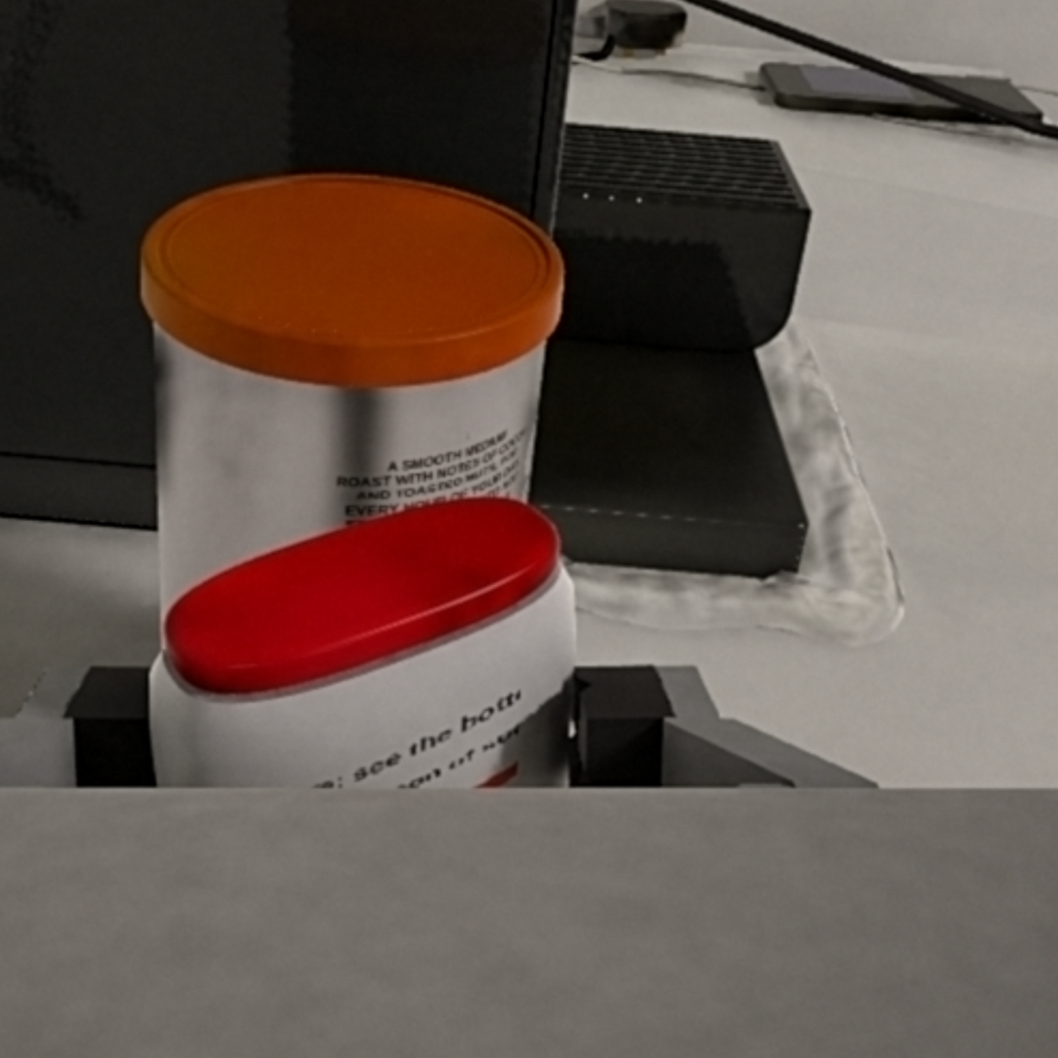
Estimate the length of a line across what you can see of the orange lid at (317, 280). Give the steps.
Actual span ~ 7.3 cm
Endpoints: (141, 280), (562, 280)
Span in the image = 562 - 141 = 421 px
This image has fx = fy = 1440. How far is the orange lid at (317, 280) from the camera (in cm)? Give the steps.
Distance from the camera = focal length * actual span / span in the image = 1440 * 7.3 / 421 = 25.0 cm
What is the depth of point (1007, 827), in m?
0.111
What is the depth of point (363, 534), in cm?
16.0
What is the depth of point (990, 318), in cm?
57.4
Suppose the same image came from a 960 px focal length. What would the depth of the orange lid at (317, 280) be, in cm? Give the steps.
Distance from the camera = focal length * actual span / span in the image = 960 * 7.3 / 421 = 16.6 cm
